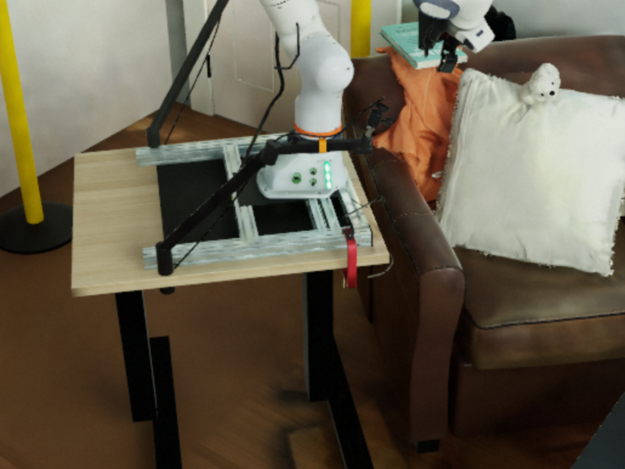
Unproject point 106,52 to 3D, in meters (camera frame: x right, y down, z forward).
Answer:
(-0.839, -0.739, 4.392)

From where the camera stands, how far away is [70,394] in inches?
127.36

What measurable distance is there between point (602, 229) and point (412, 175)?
516 millimetres

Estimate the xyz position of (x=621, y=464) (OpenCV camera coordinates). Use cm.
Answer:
(65.3, 48.7, 237.1)

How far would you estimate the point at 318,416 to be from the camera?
3160 mm

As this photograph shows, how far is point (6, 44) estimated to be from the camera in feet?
11.641

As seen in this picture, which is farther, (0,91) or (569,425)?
(0,91)

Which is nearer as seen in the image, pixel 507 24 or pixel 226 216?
pixel 226 216

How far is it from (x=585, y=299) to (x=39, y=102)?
231.3 centimetres

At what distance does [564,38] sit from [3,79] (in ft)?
5.965

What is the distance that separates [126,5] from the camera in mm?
4400

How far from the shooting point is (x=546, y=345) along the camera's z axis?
2813mm

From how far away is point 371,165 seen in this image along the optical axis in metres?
3.040

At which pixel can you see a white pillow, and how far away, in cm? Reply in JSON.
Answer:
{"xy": [564, 196], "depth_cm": 281.7}

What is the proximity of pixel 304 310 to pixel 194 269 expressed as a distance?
1.870 feet

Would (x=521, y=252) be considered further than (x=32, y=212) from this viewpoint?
No

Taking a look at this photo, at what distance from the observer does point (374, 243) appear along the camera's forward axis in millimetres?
2572

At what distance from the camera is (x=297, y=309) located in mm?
3578
